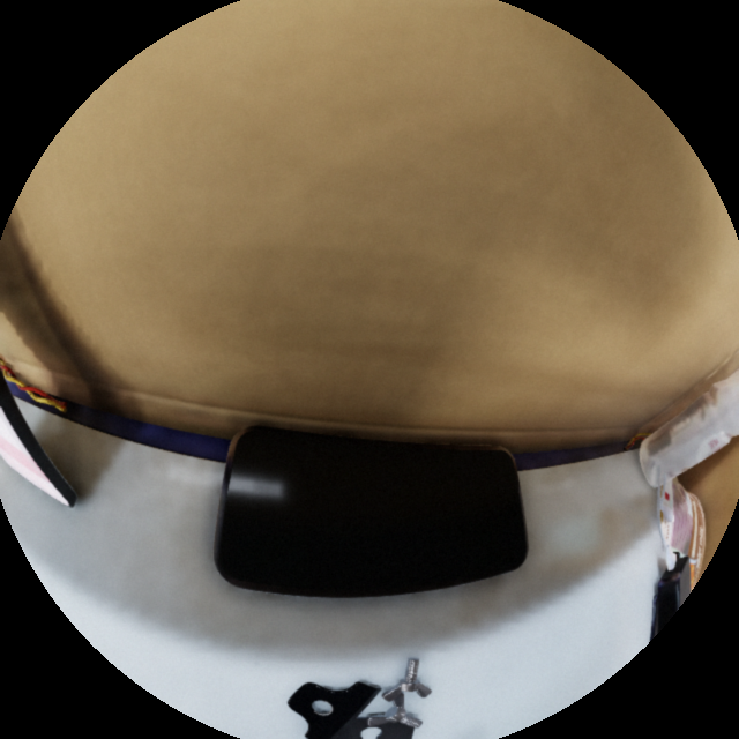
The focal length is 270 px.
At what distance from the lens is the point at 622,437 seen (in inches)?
7.85

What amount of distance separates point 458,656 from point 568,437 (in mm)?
171

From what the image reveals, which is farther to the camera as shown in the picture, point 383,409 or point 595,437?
point 595,437

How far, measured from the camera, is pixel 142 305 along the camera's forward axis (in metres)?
0.06

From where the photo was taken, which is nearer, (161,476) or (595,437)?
(161,476)

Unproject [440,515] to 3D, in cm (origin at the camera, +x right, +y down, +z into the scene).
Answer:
(3.3, 6.8, 11.1)

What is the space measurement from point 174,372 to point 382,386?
8.2 centimetres

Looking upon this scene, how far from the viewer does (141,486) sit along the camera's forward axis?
8.8cm

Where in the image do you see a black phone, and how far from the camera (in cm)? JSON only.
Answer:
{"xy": [378, 546], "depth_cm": 9.7}

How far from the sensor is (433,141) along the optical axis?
3.5cm

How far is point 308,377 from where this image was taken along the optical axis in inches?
3.62

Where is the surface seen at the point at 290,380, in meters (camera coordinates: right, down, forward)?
(-0.028, 0.004, 0.093)

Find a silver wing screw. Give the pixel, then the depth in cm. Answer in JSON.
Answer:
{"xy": [411, 663], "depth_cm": 6.7}

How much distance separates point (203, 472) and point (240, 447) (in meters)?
0.03

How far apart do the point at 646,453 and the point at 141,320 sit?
423 mm

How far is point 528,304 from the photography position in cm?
6.7

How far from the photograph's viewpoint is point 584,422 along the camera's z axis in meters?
0.15

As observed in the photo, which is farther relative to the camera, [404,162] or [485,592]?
[485,592]

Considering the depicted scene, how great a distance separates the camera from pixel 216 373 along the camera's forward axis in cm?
8.8
